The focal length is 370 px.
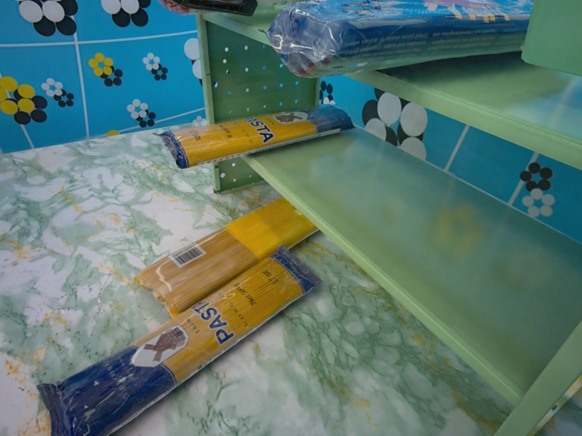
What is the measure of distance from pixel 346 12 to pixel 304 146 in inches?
12.28

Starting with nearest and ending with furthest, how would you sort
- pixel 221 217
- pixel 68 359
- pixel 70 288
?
pixel 68 359
pixel 70 288
pixel 221 217

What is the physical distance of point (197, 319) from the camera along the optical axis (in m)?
0.367

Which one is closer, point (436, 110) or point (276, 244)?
point (436, 110)

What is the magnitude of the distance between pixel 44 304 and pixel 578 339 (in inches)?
19.08

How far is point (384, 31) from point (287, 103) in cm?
43.8

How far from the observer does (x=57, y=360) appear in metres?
0.362

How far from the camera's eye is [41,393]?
31.2 centimetres

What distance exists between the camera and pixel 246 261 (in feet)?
1.462

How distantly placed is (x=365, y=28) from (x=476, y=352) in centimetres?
21.3

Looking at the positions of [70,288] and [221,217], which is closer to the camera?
[70,288]

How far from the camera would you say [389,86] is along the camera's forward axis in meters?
0.238

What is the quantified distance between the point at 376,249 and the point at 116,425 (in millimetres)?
262

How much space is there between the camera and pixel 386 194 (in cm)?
40.6

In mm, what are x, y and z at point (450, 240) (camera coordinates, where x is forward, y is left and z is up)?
(343, -150, -22)

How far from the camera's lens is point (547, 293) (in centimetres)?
29.4

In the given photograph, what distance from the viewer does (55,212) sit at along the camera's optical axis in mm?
557

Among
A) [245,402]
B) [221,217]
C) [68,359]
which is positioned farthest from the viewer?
[221,217]

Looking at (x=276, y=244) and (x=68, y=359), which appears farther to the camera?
(x=276, y=244)

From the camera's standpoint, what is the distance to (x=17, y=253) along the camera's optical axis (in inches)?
18.98

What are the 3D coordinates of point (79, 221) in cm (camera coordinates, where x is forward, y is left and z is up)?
(54.3, 31.3, -0.5)

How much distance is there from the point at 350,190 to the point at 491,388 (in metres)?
0.241

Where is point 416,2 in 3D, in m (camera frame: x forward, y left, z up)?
(0.224, -0.077, 0.132)
